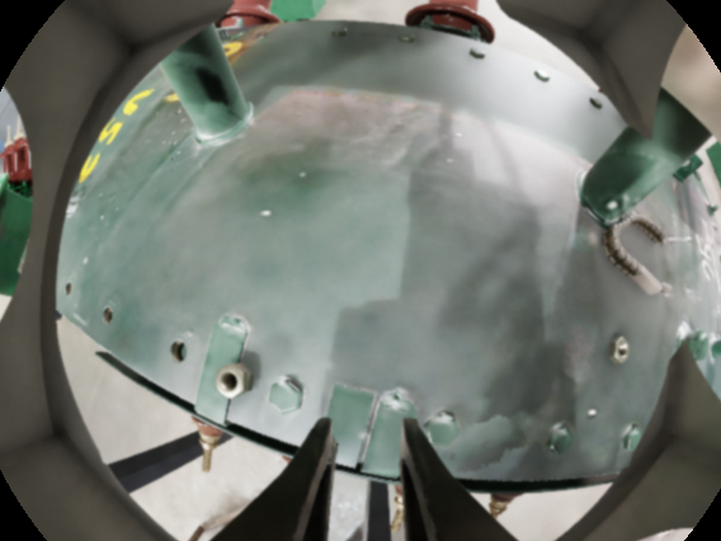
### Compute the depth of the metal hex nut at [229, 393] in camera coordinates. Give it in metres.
Depth: 0.116 metres.

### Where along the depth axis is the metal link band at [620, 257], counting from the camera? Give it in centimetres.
13.3 centimetres.

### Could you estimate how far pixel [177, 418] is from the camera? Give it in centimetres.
It's 87.0 centimetres away.

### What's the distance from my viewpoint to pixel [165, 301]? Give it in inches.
About 5.7 inches from the camera.

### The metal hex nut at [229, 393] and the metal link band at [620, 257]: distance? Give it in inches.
They're about 9.7 inches apart.

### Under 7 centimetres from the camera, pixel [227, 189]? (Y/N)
N.

